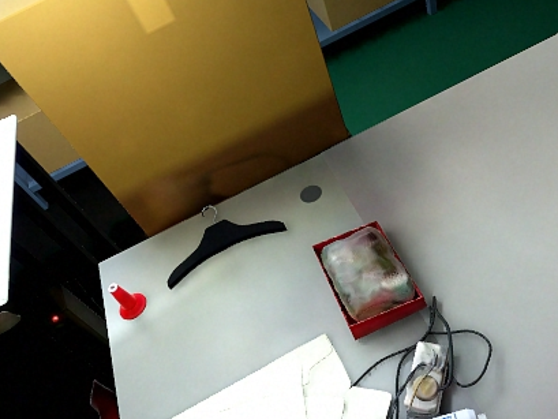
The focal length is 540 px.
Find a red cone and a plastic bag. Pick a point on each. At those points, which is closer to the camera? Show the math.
Red cone: pixel (128, 305), depth ≈ 121.6 cm
Plastic bag: pixel (375, 273), depth ≈ 103.2 cm
Compare the depths: 103.2 < 121.6
Closer: plastic bag
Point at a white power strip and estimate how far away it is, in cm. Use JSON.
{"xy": [444, 352], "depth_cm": 93.8}
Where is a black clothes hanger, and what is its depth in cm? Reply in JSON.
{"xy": [210, 246], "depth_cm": 127.4}
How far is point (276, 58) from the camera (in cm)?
118.4
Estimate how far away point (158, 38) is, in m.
1.065
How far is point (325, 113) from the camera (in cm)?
133.4
